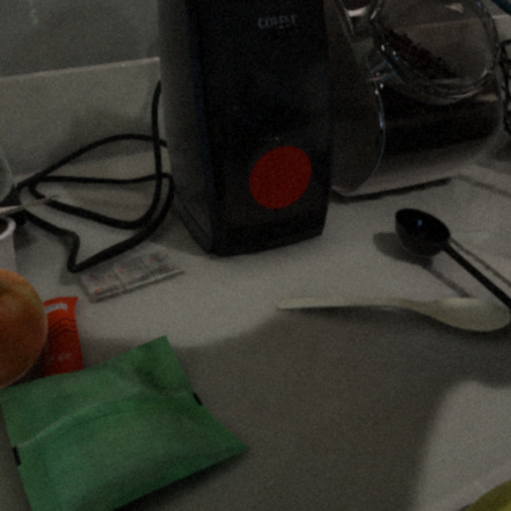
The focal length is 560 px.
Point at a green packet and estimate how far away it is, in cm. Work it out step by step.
Position in the image: (93, 469)
Edges: (17, 465), (202, 403)
Span in the image = √((202 - 17)² + (465 - 403)²) = 195 px
Physical span ≈ 9.7 cm
Distance from the camera = focal length · physical span / span in the image = 560 · 9.7 / 195 = 27.9 cm
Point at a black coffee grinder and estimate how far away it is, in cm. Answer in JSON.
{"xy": [272, 130], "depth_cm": 40.0}
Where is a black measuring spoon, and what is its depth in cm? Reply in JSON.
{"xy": [421, 230], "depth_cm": 46.1}
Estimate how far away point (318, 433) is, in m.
0.29
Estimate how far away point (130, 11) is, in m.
0.62
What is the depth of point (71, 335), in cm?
35.5
